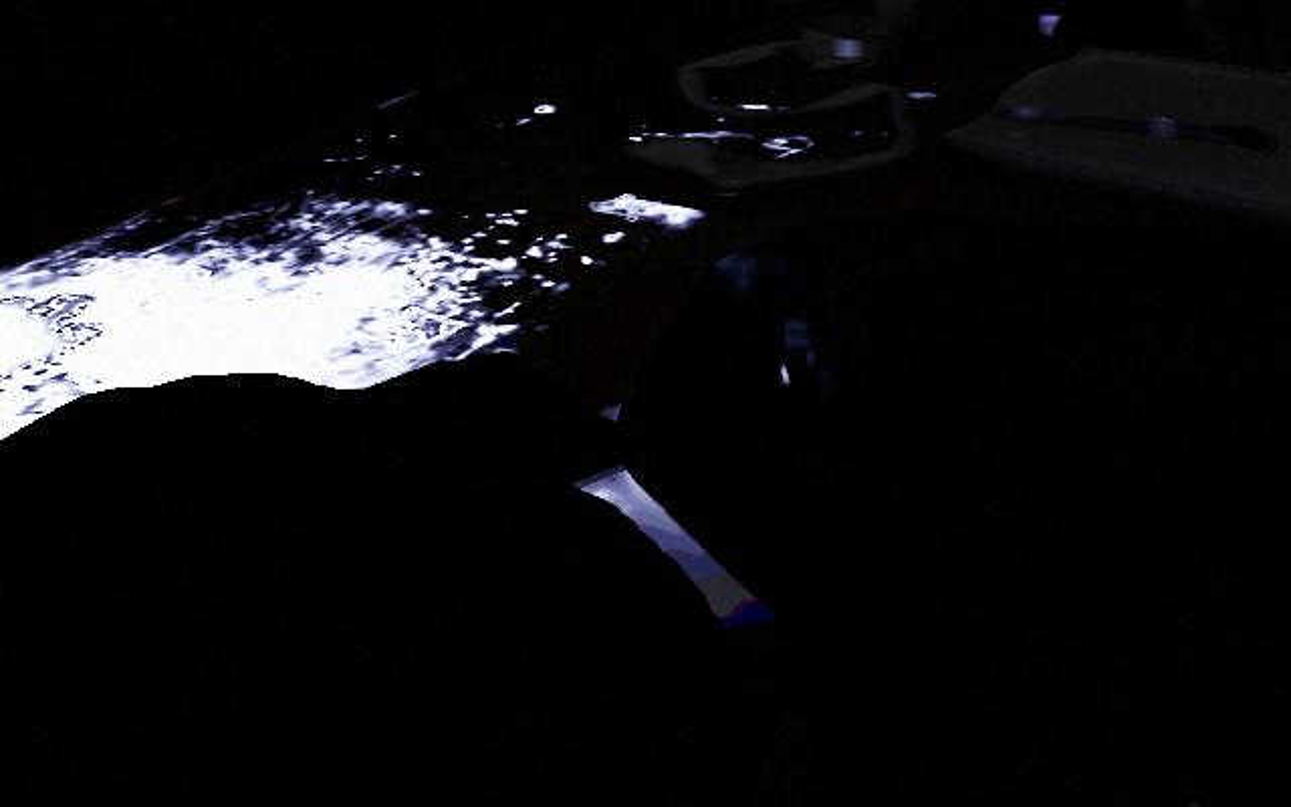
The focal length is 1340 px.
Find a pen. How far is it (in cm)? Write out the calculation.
Position in the image: (1156, 126)
Endpoints: (992, 107), (1232, 134)
Apparent span = √((1232 − 992)² + (134 − 107)²) = 242 px
Actual span ≈ 16.2 cm
Depth = focal length × actual span / apparent span = 1340 × 16.2 / 242 = 89.7 cm
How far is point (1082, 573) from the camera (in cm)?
36.1
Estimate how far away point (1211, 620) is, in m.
0.325
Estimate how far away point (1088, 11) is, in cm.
117.9
